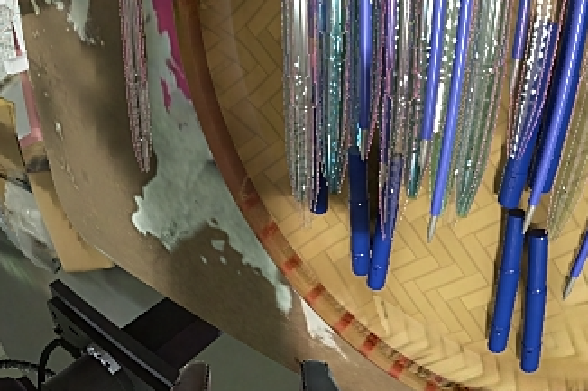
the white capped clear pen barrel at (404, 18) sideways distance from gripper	Right: 4 cm
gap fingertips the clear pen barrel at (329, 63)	9 cm
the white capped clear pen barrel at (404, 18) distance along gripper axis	7 cm
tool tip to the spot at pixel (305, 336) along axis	11 cm
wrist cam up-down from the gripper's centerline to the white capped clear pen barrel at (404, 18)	Up: 5 cm
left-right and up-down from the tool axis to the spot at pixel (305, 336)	Right: 2 cm, down: 11 cm
